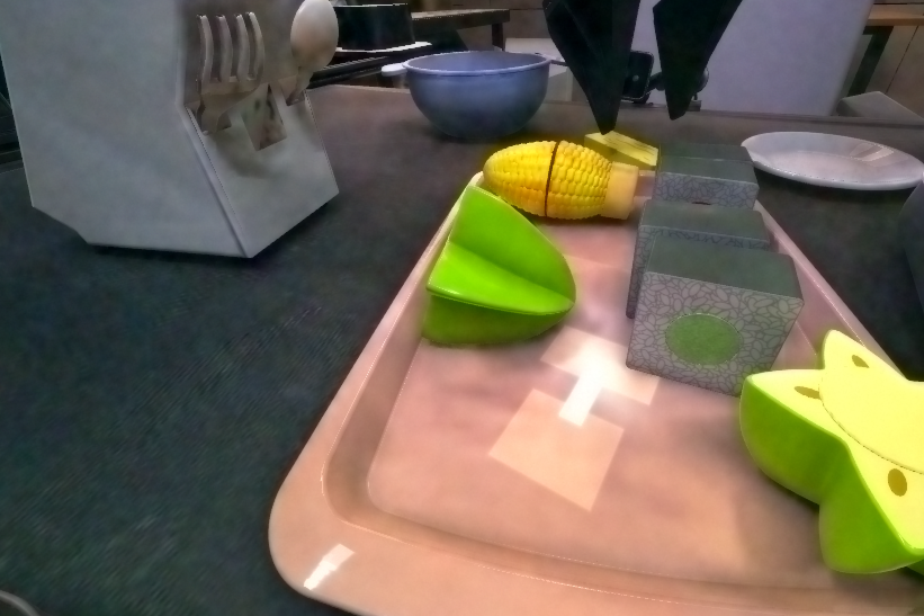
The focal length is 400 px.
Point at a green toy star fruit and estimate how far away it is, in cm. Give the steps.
Location: (480, 256)
Opposite edges: (438, 257), (569, 311)
Span in pixels = sqrt((569 - 438)**2 + (311 - 257)**2) = 142 px
Real span ~ 4.4 cm
Depth = focal length * real span / span in pixels = 400 * 4.4 / 142 = 12.4 cm
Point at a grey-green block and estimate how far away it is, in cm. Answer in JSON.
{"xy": [744, 155], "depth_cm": 16.8}
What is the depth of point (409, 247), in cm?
19.4
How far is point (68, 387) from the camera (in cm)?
12.7
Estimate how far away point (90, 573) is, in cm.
8.5
